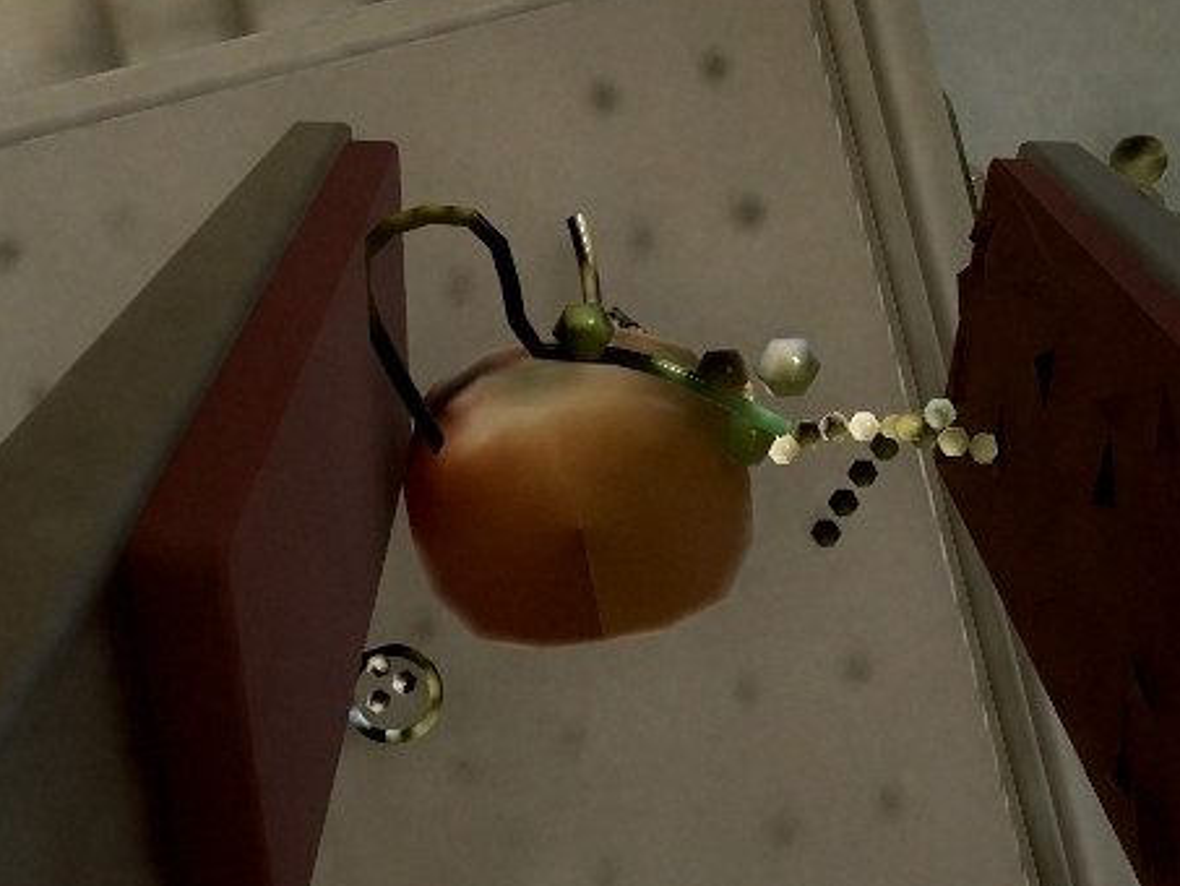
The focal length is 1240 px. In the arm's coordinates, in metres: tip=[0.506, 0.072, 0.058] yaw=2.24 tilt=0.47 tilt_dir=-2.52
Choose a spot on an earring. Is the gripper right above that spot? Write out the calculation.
Earring: pixel (373, 665)
Spot straight below the gripper: (634, 327)
Offset right in the image ~ -0.023 m
Offset up in the image ~ -0.031 m
Image right, in the arm's axes = (cos(yaw), sin(yaw)) = (cos(2.24), sin(2.24)) = (-0.620, 0.784)
Image up, in the arm's axes = (-sin(yaw), cos(yaw)) = (-0.784, -0.620)
Move = offset right * image right + offset up * image up = -0.023 * (-0.620, 0.784) + (-0.031) * (-0.784, -0.620) = (0.039, 0.001) m
New position = tip + move = (0.506, 0.072) + (0.039, 0.001) = (0.545, 0.073) m
Length of the move = sqrt(0.039**2 + 0.001**2) = 0.039 m
Lined up (within 0.02 m)? 0.039 >= 0.02, so no
